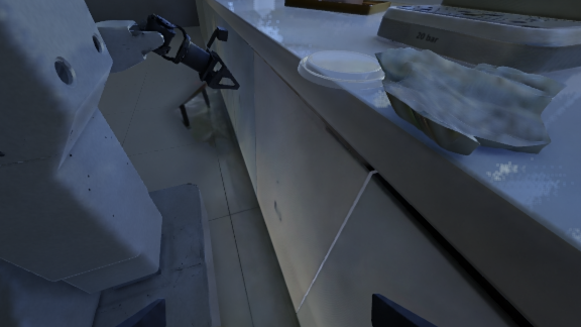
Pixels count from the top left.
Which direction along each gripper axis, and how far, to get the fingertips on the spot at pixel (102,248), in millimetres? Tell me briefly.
Move 297mm left, 138mm down and 273mm forward.

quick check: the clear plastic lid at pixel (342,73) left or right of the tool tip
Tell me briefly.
Right, I think.

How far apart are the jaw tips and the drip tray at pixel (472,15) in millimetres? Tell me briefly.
350mm from the fingertips.

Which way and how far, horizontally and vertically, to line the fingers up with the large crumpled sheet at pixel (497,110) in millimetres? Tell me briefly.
137mm right and 89mm up.

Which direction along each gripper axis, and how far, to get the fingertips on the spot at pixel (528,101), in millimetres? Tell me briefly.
It's 151mm right, 94mm up and 34mm forward.

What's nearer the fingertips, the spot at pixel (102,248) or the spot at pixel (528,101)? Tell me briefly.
The spot at pixel (528,101) is the nearer one.

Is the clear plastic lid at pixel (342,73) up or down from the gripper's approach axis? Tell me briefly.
It's up in the gripper's frame.

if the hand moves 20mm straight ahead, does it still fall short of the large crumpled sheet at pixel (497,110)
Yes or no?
Yes.

